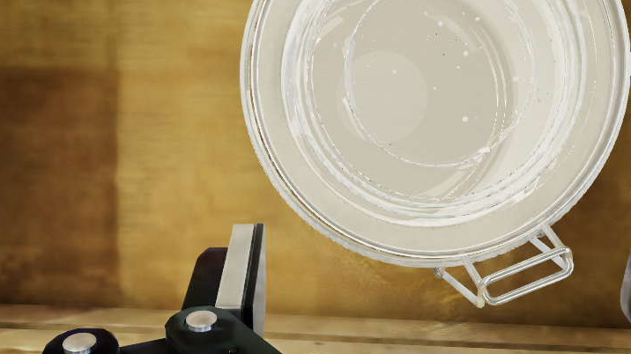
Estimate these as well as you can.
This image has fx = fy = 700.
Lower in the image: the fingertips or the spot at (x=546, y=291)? The spot at (x=546, y=291)
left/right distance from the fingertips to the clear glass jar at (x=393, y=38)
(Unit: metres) 0.011 meters to the left
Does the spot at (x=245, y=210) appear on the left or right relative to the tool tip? Left
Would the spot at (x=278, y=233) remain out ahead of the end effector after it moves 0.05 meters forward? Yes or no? Yes
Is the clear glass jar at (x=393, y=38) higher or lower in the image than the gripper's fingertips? Higher
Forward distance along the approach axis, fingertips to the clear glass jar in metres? ~0.016 meters
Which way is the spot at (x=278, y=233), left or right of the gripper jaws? Left
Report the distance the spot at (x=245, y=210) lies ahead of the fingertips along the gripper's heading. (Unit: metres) ~0.091 meters
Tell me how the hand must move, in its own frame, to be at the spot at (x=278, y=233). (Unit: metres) 0.042 meters to the left / 0.042 meters down / 0.088 meters forward
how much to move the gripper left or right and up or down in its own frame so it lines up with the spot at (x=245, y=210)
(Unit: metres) 0.054 meters to the left / 0.034 meters down
